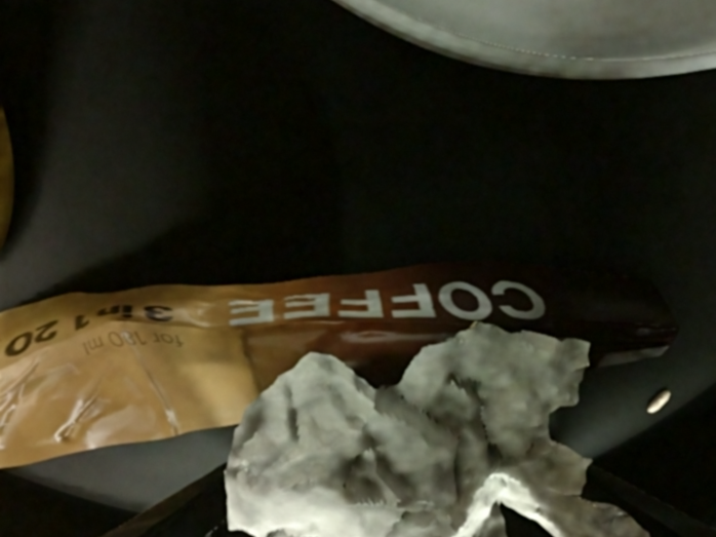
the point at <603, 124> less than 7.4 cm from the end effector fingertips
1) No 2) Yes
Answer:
1
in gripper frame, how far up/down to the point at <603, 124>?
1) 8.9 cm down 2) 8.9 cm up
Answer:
2
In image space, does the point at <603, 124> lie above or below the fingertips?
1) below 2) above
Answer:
2
